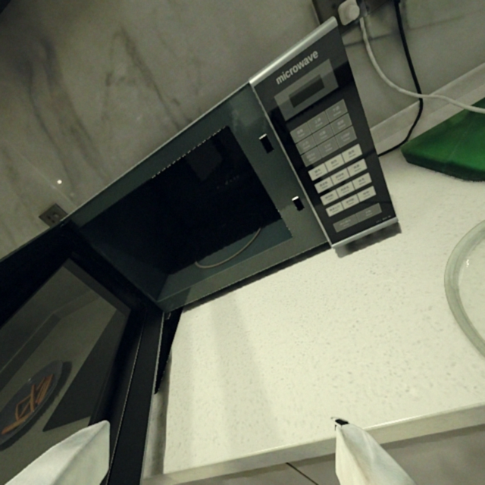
(1) Where is point [367, 214] vertically relative to where my hand is pointing, in the wrist camera image? Answer in a sentence.
Solution: For the arm to point straight at point [367, 214], its up/down shift in the gripper's own frame is 4.1 inches up.
(2) How far left or right should I steer the arm to line up with point [334, 395]? Answer in a sentence.
Solution: The lateral shift required before the jaws line up with point [334, 395] is 3.9 inches right.
(3) By how much should the gripper move forward to bring its tips level with point [121, 354]? Answer in a sentence.
Solution: Looking down the gripper's axis, the fingertips are behind point [121, 354] by 10.8 inches.
